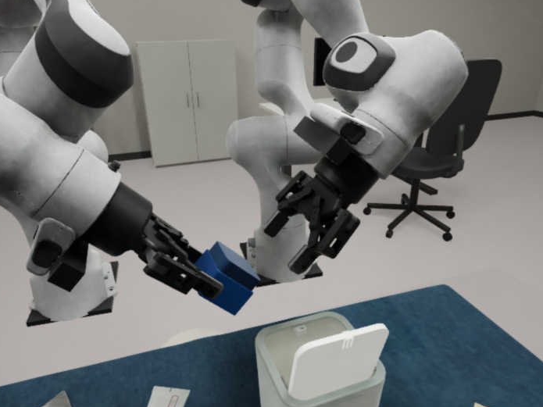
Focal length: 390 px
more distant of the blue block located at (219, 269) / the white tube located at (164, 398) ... white tube
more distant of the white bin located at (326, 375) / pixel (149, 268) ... white bin located at (326, 375)
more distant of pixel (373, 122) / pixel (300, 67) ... pixel (300, 67)
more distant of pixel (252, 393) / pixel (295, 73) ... pixel (295, 73)
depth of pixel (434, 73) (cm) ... 45.8
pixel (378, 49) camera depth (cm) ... 49.0
